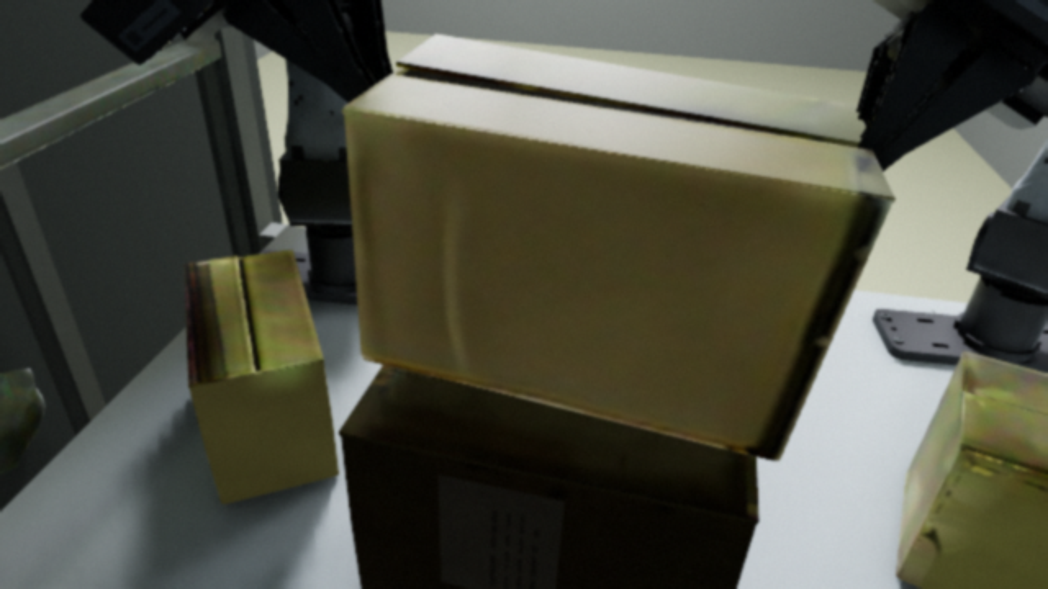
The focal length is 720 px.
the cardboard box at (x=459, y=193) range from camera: 29 centimetres
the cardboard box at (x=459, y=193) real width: 20 centimetres
